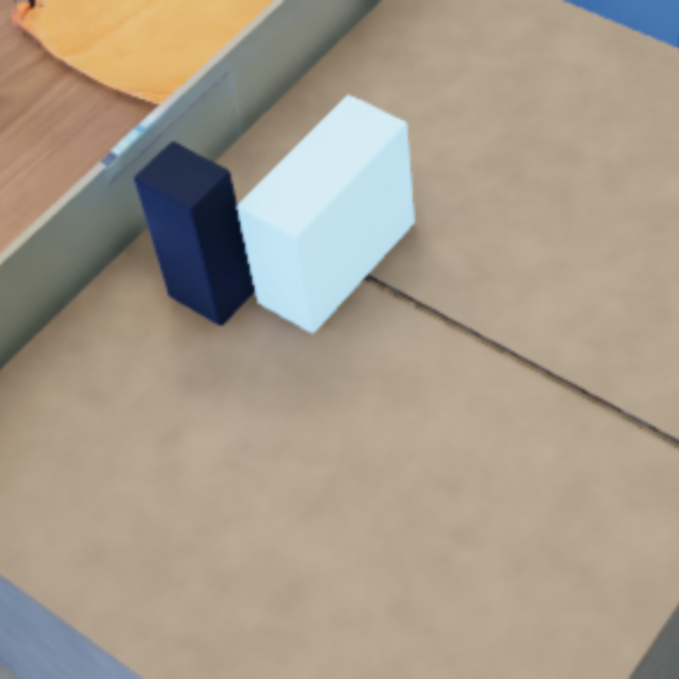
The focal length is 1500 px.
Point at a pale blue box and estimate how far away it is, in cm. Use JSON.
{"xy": [357, 196], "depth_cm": 77.9}
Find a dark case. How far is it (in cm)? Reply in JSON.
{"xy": [182, 218], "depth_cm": 75.2}
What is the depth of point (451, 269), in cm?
83.0
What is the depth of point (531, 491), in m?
0.74
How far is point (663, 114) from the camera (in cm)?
88.8
